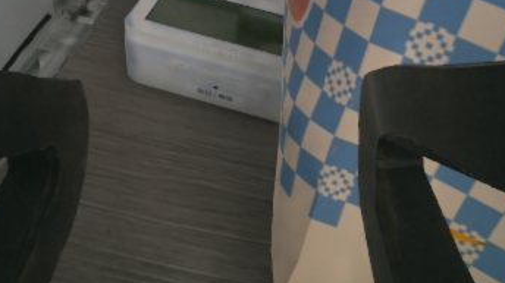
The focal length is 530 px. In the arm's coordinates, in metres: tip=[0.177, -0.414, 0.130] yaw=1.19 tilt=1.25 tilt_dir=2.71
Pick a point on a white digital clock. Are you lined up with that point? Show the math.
White digital clock: pixel (162, 27)
Where the gripper would land, going straight down: below the picture
Error right in the picture ≈ -0.034 m
Error up in the picture ≈ 0.215 m
Picture right, in the arm's axes = (cos(yaw), sin(yaw)) = (cos(1.19), sin(1.19)) = (0.372, 0.928)
Picture up, in the arm's axes = (-sin(yaw), cos(yaw)) = (-0.928, 0.372)
Move = error right × picture right + error up × picture up = -0.034 × (0.372, 0.928) + 0.215 × (-0.928, 0.372) = (-0.212, 0.048) m
Target = tip + move = (0.177, -0.414) + (-0.212, 0.048) = (-0.035, -0.366) m
Length of the move = √((-0.212)² + 0.048²) = 0.217 m
Lined up (within 0.02 m)? 0.217 ≥ 0.02, so no
